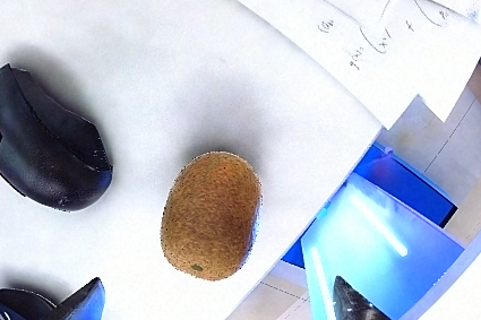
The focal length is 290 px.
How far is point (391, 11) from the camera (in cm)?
13.3
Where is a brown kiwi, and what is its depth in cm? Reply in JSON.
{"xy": [208, 190], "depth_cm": 12.8}
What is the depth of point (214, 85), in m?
0.155
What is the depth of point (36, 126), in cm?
13.0
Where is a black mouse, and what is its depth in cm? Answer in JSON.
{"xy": [24, 118], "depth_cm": 12.6}
